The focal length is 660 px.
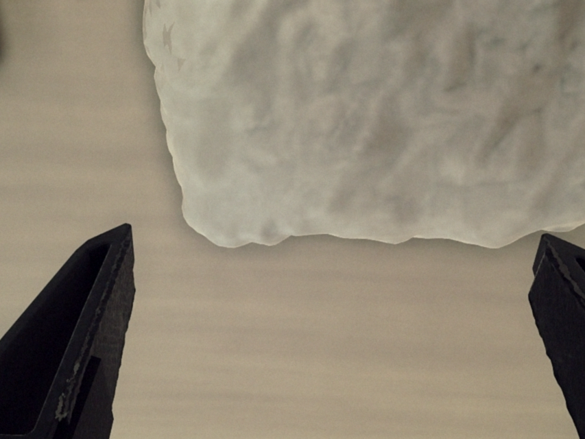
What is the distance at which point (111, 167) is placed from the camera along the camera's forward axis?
176 mm

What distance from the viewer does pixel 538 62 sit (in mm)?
130

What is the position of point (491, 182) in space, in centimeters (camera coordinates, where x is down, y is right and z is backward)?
(-0.8, 4.4, -14.5)

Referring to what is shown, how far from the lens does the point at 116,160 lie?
0.573 feet

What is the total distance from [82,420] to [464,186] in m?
0.099

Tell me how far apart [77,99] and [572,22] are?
114 millimetres

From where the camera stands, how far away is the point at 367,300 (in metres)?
0.201

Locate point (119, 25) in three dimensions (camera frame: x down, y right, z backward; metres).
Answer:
(-0.045, -0.040, -0.154)

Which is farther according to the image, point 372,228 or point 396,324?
point 396,324

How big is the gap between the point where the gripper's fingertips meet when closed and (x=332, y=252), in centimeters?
6.7

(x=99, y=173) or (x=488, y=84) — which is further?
(x=99, y=173)

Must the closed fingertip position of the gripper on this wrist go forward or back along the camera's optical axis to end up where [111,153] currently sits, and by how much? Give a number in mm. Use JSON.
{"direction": "forward", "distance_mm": 50}

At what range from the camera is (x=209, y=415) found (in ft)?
0.767

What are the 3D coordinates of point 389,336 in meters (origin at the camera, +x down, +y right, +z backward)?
(0.037, 0.031, -0.209)

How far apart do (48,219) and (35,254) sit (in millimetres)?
14

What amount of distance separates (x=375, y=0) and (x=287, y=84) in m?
0.025

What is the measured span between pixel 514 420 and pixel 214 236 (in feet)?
0.455

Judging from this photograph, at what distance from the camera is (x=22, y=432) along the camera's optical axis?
9.3 cm

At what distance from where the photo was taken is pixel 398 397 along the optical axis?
0.741 feet

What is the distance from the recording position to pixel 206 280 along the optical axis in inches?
7.79

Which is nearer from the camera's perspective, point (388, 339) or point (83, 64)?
point (83, 64)

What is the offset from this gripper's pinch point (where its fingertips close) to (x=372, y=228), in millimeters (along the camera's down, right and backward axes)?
(-2, 11, -30)

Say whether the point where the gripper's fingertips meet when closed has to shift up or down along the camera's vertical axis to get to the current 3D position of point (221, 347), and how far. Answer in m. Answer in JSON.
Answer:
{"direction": "down", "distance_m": 0.037}

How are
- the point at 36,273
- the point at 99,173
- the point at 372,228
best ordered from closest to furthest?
the point at 372,228, the point at 99,173, the point at 36,273

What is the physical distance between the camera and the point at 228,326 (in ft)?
0.684

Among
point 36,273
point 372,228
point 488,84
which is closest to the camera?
point 488,84

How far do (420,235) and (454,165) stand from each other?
2.5 centimetres
